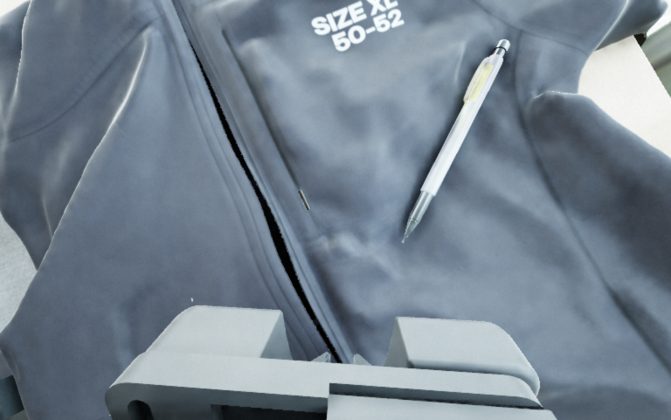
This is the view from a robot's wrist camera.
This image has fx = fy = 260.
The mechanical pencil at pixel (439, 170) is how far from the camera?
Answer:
I'd say 16.1 cm.
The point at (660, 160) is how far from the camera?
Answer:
I'd say 13.5 cm.
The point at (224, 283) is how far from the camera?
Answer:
I'd say 16.0 cm.
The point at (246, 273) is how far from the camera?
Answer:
I'd say 15.9 cm.
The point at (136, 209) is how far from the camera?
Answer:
I'd say 16.3 cm.
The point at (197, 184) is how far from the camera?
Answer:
I'd say 16.9 cm.
